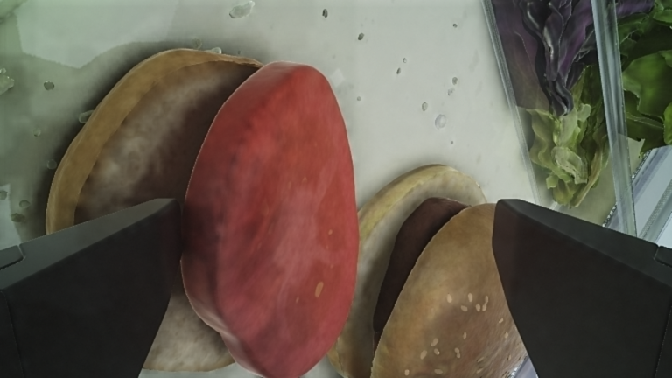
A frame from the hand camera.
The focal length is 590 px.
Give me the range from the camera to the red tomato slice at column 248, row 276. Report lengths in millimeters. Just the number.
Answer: 124
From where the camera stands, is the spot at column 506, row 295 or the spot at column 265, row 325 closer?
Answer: spot at column 506, row 295
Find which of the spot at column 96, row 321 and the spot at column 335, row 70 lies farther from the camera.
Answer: spot at column 335, row 70
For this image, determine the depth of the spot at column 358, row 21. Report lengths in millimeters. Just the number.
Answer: 180
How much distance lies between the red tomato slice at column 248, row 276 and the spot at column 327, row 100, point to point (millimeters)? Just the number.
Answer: 47
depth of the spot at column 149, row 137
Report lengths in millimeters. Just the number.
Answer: 124
